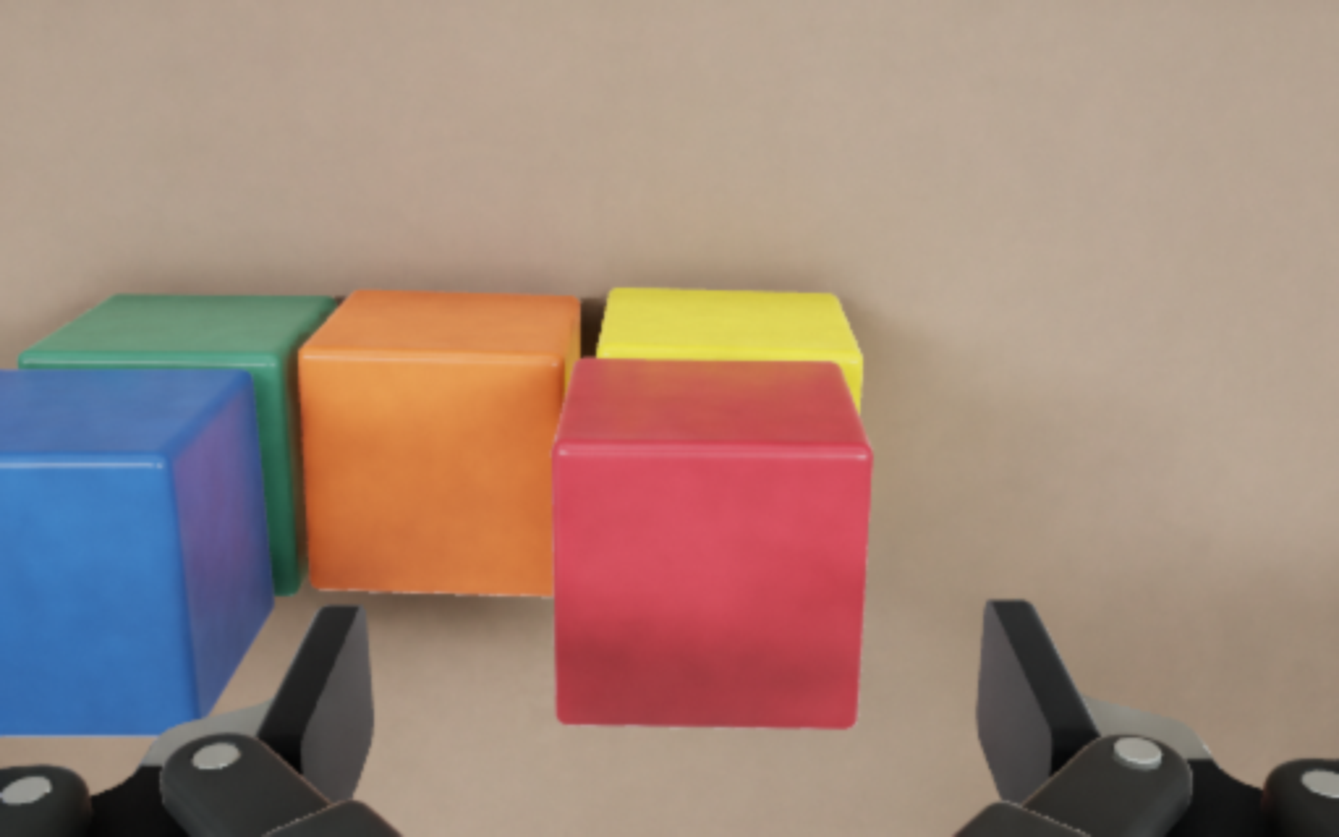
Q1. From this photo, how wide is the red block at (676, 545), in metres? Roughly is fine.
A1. ~0.05 metres

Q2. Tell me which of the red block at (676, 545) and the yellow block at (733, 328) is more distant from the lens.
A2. the yellow block

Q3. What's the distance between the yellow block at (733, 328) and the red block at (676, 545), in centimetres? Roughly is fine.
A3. ~7 centimetres

